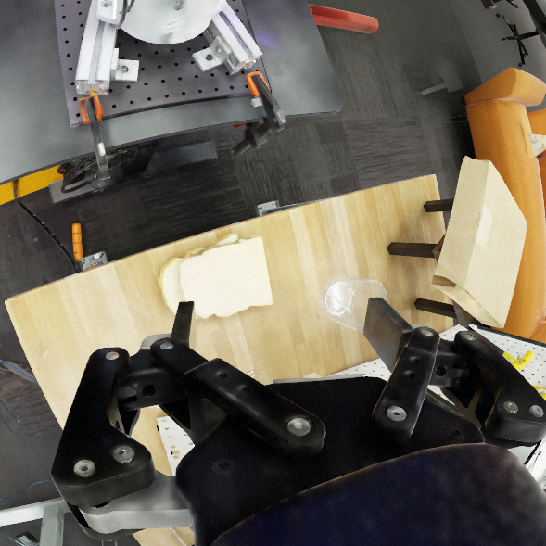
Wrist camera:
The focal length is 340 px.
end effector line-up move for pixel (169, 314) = 11.2 cm left / 15.7 cm down
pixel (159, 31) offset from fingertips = 10.8 cm left / 24.7 cm up / 28.2 cm forward
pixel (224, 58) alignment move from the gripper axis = 2.4 cm left / 22.6 cm up
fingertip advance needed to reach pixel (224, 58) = 35.7 cm
